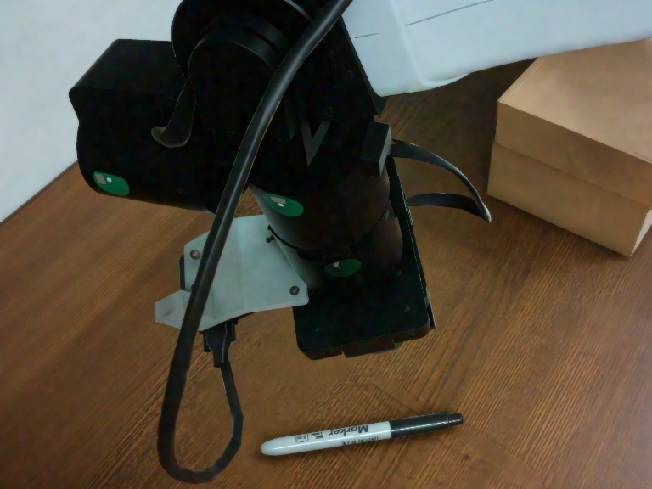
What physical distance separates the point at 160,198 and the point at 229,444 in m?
0.117

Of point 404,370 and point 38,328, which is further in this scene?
point 38,328

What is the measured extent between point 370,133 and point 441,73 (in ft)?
0.202

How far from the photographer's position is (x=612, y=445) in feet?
1.709

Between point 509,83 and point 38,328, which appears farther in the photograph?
point 509,83

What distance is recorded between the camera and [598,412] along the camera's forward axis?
538mm

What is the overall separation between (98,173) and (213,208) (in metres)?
0.052

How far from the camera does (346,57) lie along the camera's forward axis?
0.242 meters

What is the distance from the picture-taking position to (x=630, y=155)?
0.563 m

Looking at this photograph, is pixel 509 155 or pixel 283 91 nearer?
pixel 283 91

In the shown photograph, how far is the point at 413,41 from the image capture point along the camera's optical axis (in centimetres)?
23.3

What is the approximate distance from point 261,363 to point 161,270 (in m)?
0.128

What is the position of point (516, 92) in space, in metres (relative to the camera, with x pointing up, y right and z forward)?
(0.120, 0.150, 0.614)

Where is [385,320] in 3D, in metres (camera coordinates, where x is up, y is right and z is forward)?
(-0.037, 0.029, 0.377)

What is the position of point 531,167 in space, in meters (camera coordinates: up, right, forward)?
(0.062, 0.166, 0.631)

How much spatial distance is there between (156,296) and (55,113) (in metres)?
0.204

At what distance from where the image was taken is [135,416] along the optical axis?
55.3 cm

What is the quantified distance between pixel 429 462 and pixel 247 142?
1.156 feet

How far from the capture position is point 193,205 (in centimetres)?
33.1

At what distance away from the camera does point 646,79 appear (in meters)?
0.619

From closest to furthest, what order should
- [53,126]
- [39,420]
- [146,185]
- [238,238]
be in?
[146,185], [238,238], [39,420], [53,126]

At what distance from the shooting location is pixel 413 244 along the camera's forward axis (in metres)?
0.392

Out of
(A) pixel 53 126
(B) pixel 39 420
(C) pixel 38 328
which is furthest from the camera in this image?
(A) pixel 53 126
